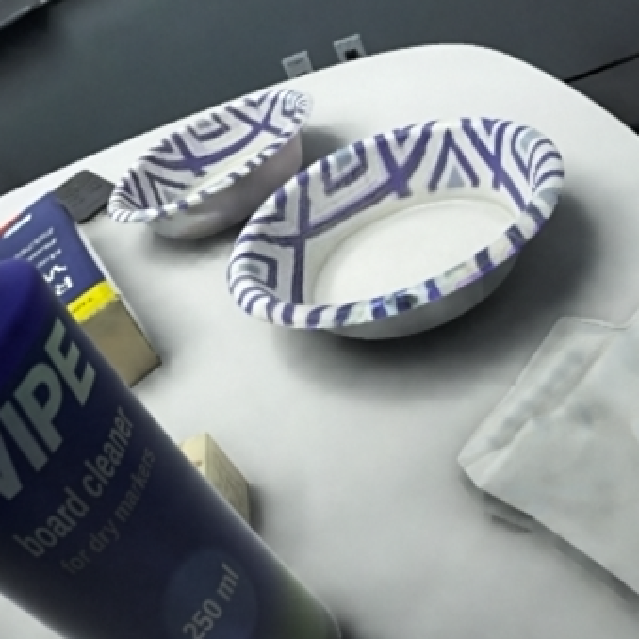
Q1. I want to know how far the patterned paper bowl located at (413, 200) is from point (240, 509). Measure in millimetres. Digits only.
A1. 184

Q2. Point (517, 236) to point (157, 604), how far? Measure in millimetres. Digits only.
A2. 170

Q3. In the actual world, point (564, 470) is how far from point (266, 607)? Measure in millimetres. Digits only.
A3. 92

Q4. Using depth, how far is point (615, 225) from point (63, 498)? Measure in millimetres. Digits only.
A4. 247

Q5. Find the depth of the patterned paper bowl located at (413, 200). Measure in millimetres. Digits only.
A5. 350

Q6. Point (266, 607) vs point (240, 509), which is nearer the lens?
A6. point (266, 607)

Q7. Find the distance between point (615, 225) and the camera. Measure in millimetres. Digits only.
A7. 280

Q8. Which of these two is further from the camera: point (63, 498), point (564, 470)?
A8. point (564, 470)

